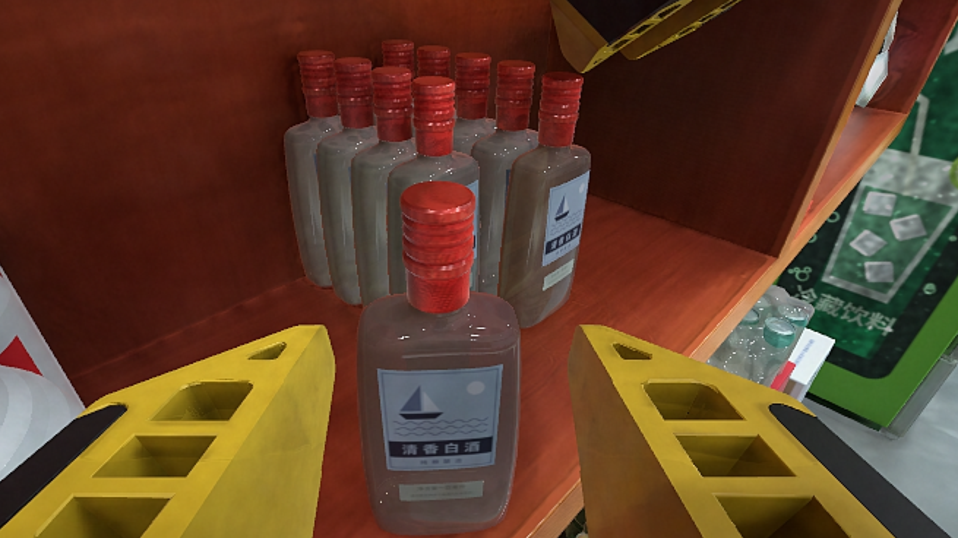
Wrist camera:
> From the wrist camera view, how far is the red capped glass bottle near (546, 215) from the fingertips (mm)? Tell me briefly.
Roughly 216mm.
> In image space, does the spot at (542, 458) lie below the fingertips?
Yes.
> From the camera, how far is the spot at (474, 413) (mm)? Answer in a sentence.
I'd estimate 183mm.
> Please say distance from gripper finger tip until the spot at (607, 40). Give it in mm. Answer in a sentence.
Distance is 170mm.
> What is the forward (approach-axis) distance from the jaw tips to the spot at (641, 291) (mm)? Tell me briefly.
218mm more.
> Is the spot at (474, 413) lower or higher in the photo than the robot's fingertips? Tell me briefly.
The spot at (474, 413) is lower in the photo.
